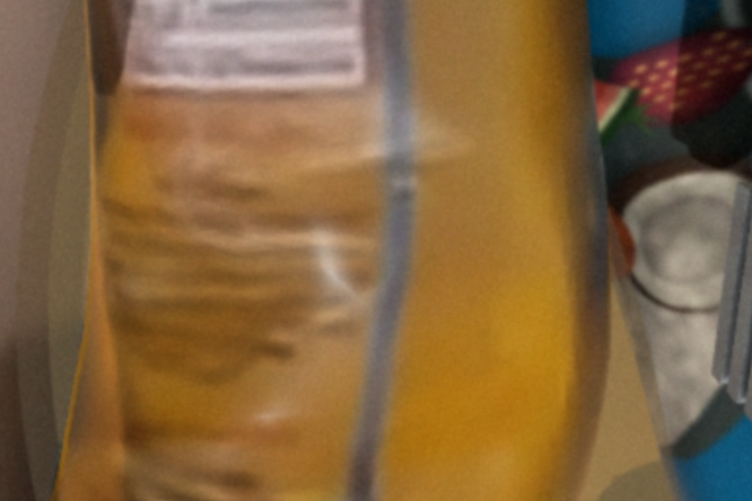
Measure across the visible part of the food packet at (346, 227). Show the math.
Physical size ≈ 8.3 cm
Edge pixels: (90, 211), (608, 244)
Size in pixels = √((608 - 90)² + (244 - 211)²) = 519 px
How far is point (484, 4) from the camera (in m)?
0.121
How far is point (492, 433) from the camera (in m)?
0.134
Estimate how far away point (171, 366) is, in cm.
13.5
